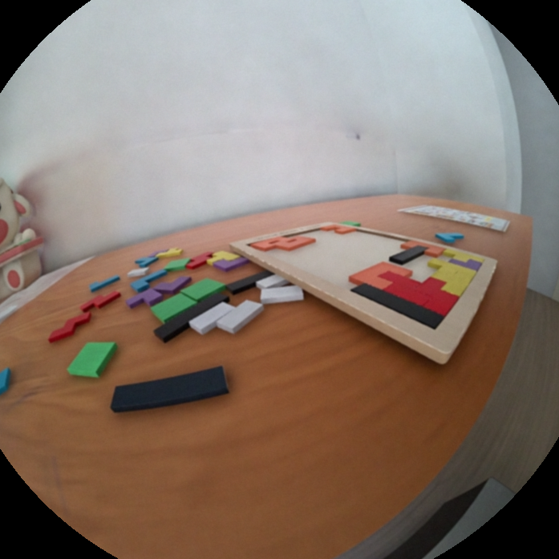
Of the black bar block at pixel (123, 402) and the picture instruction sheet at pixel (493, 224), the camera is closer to the black bar block.
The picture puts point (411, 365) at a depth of 3.5 in.
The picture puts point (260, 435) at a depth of 2.8 in.
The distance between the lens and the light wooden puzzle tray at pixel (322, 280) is 6.2 in.
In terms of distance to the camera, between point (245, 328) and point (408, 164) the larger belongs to point (408, 164).
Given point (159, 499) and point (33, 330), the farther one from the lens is point (33, 330).
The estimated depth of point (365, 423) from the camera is 2.7 in.
